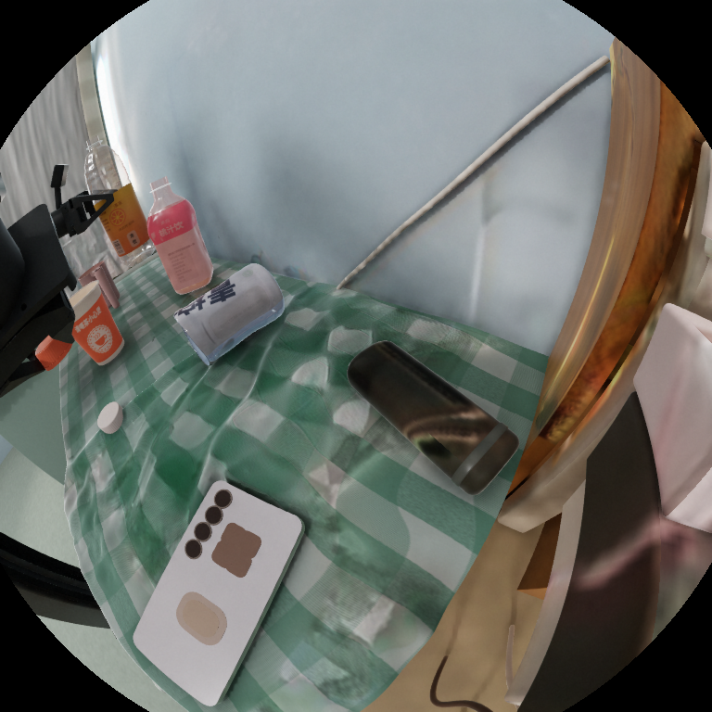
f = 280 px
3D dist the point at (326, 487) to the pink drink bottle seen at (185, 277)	40.8 cm
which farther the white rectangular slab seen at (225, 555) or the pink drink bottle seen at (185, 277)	the pink drink bottle
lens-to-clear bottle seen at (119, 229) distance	34.8 cm
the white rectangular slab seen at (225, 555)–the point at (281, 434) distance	10.2 cm
